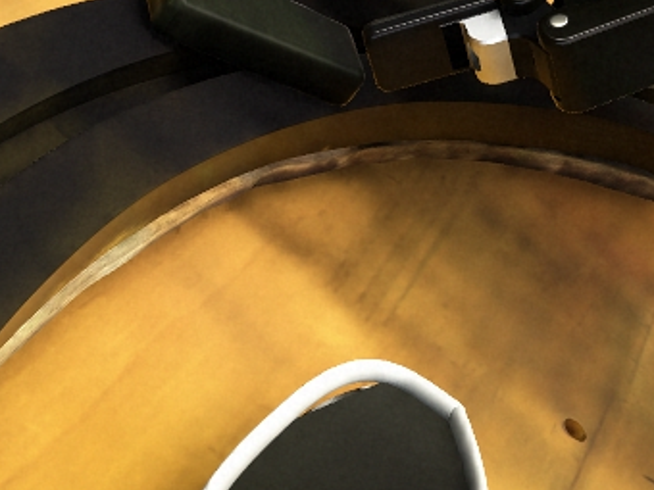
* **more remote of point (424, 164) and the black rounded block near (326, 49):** point (424, 164)
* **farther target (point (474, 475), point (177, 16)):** point (177, 16)
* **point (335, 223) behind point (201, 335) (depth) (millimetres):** 75
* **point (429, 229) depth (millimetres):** 506
